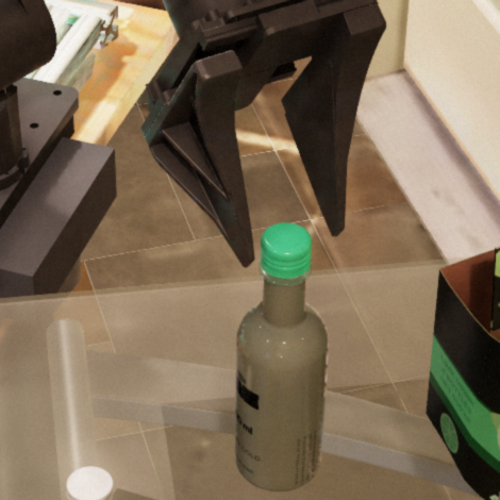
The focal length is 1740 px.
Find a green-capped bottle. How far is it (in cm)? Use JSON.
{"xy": [293, 411], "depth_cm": 91.4}
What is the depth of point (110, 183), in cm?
119.5
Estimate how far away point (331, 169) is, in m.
0.864
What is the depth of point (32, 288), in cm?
109.7
